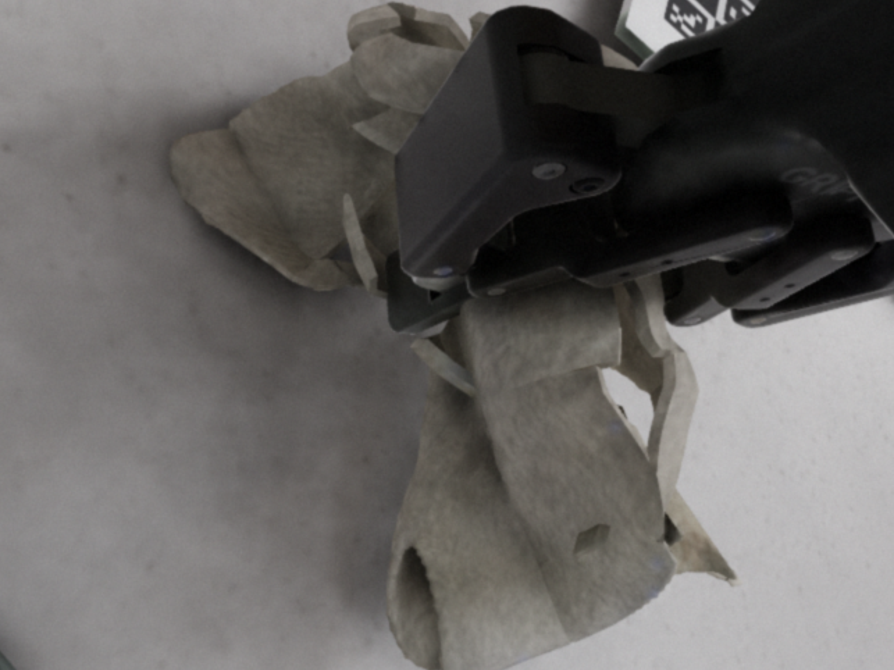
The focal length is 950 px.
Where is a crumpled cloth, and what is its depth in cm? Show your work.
Position in the image: (549, 528)
Edges: (400, 507), (685, 443)
Apparent size = sqrt((685 - 400)^2 + (507 - 443)^2) = 292 px
True size: about 6.5 cm
Depth = focal length * true size / apparent size = 950 * 6.5 / 292 = 21.1 cm
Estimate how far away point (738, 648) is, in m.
0.300
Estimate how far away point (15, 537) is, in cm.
20.7
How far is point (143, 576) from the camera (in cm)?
21.8
